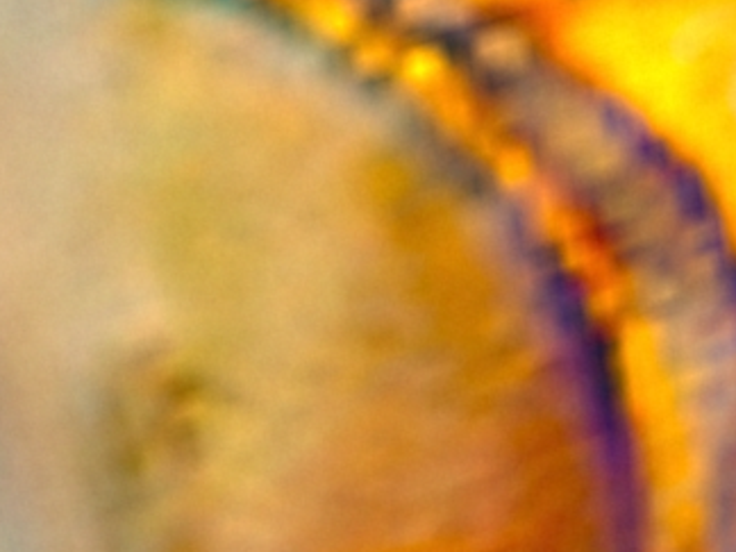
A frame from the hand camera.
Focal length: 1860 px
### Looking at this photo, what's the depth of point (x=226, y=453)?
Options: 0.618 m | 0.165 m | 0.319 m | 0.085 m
0.085 m

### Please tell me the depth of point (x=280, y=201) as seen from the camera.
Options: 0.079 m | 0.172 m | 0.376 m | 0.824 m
0.079 m

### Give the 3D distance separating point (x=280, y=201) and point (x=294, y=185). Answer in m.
0.001 m

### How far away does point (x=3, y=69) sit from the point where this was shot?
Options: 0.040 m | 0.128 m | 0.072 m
0.072 m

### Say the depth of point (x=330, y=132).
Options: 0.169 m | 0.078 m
0.078 m

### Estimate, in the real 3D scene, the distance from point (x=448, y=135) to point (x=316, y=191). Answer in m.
0.006 m

